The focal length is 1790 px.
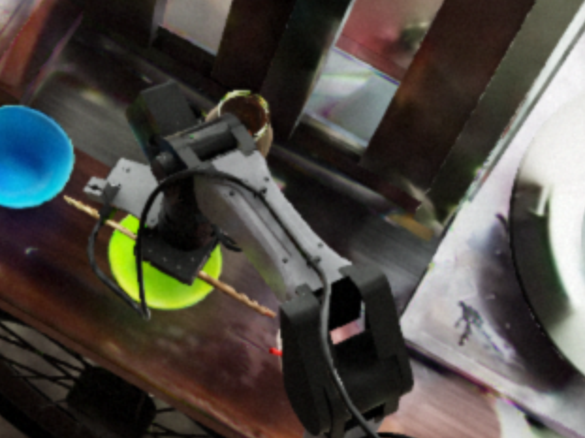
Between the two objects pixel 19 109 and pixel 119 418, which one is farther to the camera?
pixel 119 418

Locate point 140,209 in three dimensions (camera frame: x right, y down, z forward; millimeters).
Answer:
(-148, -9, 1739)

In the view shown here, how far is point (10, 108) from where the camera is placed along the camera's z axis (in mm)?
1917

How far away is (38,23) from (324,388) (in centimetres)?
69.8

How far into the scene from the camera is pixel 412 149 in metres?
1.899

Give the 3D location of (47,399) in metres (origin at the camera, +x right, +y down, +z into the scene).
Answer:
(-0.363, 0.268, 2.655)

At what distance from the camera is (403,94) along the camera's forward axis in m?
1.824

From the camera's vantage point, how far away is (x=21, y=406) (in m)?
2.607

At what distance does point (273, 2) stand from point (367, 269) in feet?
1.435

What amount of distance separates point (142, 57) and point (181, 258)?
1.188 feet

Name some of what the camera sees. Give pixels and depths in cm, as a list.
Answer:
- blue bowl (6, 166): 193.8 cm

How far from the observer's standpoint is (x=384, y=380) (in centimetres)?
147.9

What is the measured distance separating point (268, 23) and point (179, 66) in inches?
7.66

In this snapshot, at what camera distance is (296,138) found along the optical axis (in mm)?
2010

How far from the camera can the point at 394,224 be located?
199.7cm

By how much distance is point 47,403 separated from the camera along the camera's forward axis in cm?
256.6

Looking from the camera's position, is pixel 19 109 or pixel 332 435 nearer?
pixel 332 435

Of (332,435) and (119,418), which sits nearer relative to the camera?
(332,435)
